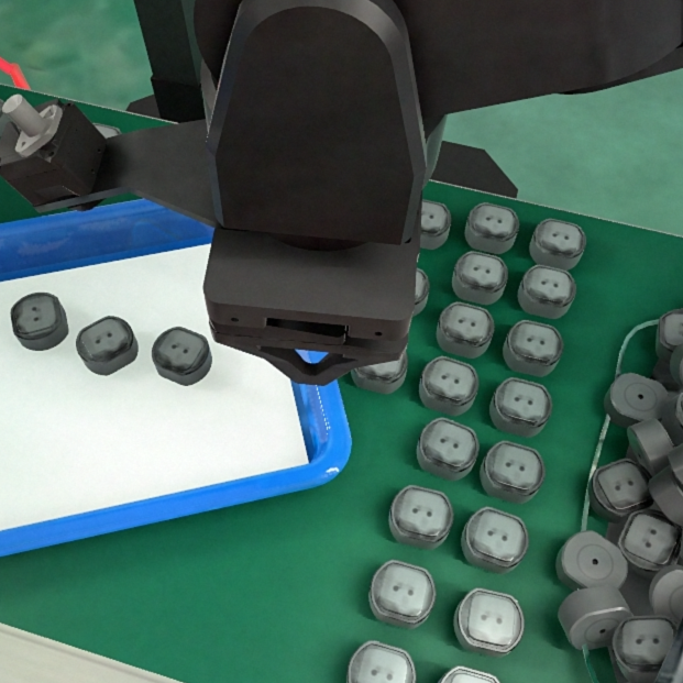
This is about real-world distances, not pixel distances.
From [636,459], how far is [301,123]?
0.261 m

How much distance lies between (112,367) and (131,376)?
0.010m

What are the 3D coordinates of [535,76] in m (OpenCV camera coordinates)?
(0.045, -0.061, 0.180)

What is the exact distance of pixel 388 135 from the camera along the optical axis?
188mm

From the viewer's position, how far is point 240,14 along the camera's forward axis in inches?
6.51

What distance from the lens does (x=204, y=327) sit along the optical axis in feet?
1.321

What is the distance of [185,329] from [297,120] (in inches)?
8.51

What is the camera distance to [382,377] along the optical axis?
37.9cm

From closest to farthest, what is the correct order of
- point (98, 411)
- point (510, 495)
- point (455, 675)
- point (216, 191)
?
1. point (216, 191)
2. point (455, 675)
3. point (510, 495)
4. point (98, 411)

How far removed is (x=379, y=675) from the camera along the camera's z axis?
31.2 centimetres

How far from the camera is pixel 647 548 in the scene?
33.3 cm

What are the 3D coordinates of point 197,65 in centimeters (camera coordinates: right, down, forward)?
(-13.2, -25.3, 71.9)

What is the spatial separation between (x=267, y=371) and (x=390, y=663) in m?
0.149

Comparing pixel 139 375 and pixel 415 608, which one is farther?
pixel 139 375

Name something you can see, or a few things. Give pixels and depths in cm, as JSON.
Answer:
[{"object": "grey component", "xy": [445, 392], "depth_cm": 37.4}, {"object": "blue tray", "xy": [325, 420], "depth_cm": 35.7}]

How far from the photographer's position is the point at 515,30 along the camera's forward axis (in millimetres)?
170

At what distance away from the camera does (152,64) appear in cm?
72.5
